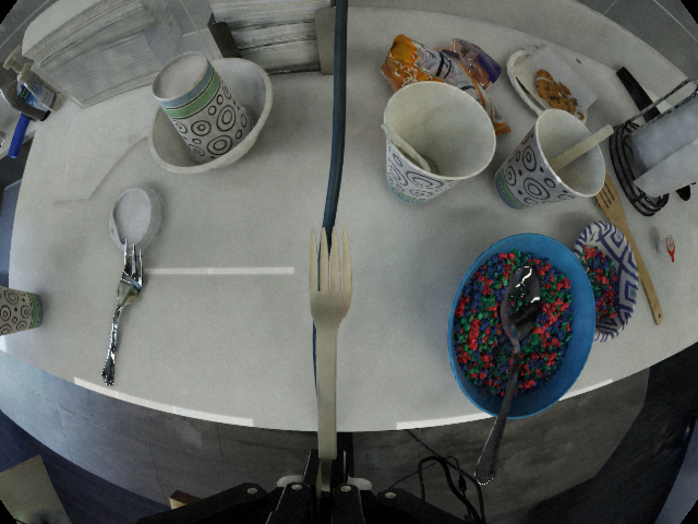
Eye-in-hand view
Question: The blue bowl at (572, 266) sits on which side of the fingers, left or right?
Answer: Right for the blue bowl at (572, 266).

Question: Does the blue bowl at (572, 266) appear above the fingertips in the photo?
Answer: Yes.

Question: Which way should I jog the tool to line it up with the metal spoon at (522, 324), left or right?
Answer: The metal spoon at (522, 324)? right.

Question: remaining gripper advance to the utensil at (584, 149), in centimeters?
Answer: 3.5 centimeters more.

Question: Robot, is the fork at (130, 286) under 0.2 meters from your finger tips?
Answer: No

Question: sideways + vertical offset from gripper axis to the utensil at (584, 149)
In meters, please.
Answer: You'd move 0.240 meters right and 0.231 meters up.

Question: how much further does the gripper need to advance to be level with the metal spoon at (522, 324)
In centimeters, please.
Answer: Close to 11.2 centimeters.

